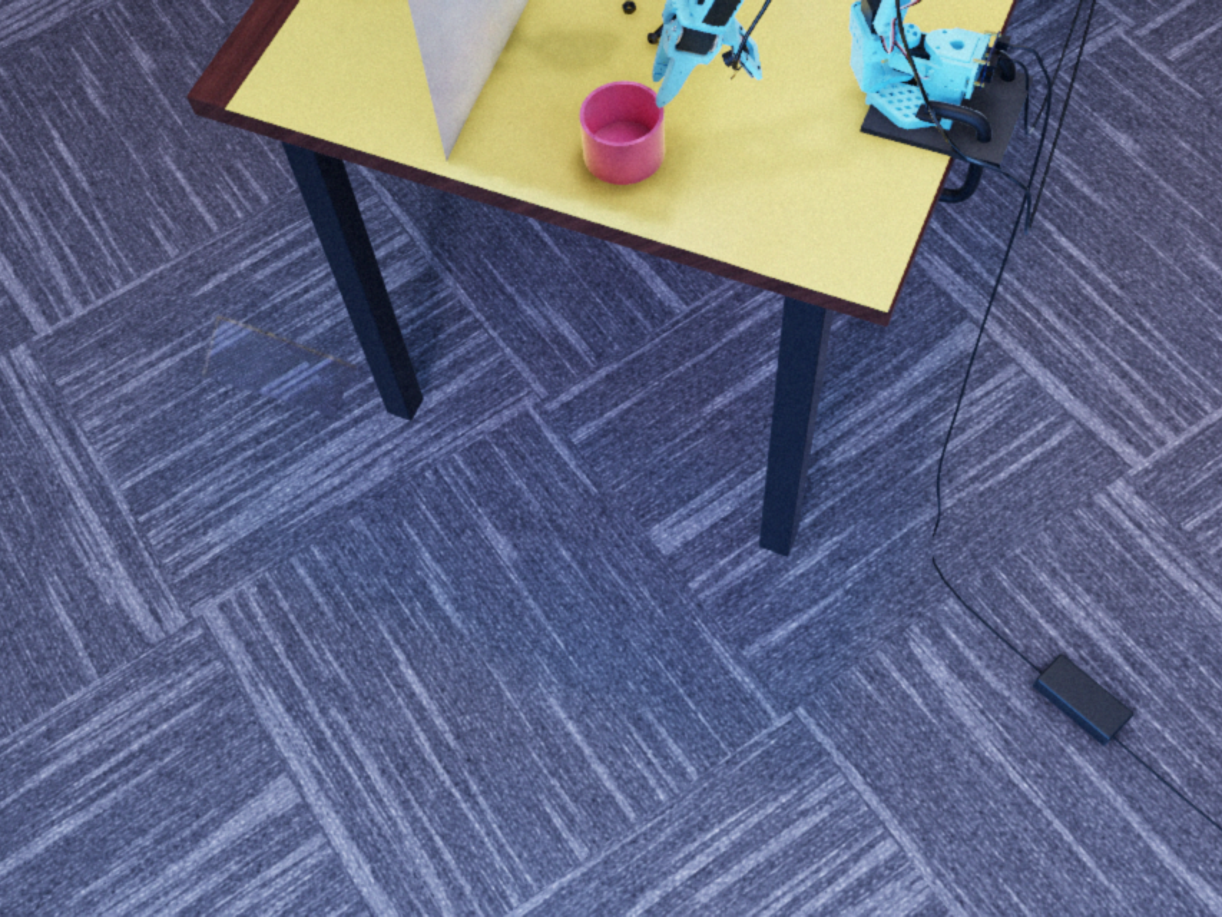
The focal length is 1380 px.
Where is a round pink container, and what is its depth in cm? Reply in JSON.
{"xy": [609, 133], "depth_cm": 136.9}
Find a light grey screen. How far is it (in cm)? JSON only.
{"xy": [460, 52], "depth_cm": 133.8}
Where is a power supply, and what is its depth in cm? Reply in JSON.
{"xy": [1093, 699], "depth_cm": 177.3}
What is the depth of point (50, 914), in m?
1.81
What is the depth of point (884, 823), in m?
1.76
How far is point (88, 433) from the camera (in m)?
2.15
